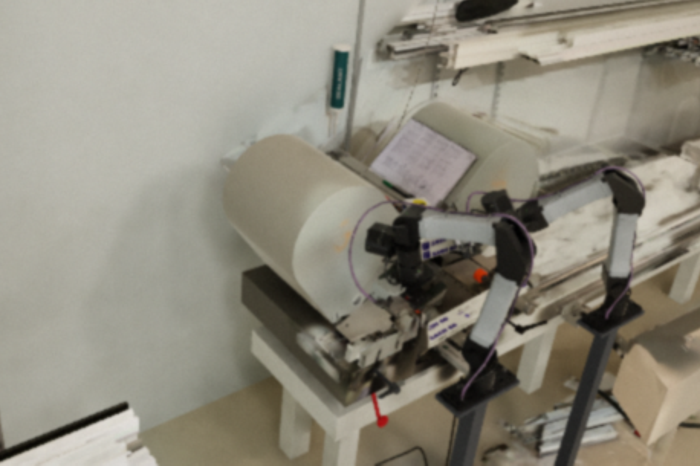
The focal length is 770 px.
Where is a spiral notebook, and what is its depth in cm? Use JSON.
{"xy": [427, 174], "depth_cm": 228.8}
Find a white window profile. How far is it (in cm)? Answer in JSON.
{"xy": [442, 332], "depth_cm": 192.9}
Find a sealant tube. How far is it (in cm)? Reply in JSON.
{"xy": [341, 57], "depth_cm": 256.5}
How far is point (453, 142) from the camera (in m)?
2.302
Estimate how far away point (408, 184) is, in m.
2.305
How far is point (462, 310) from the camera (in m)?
2.009
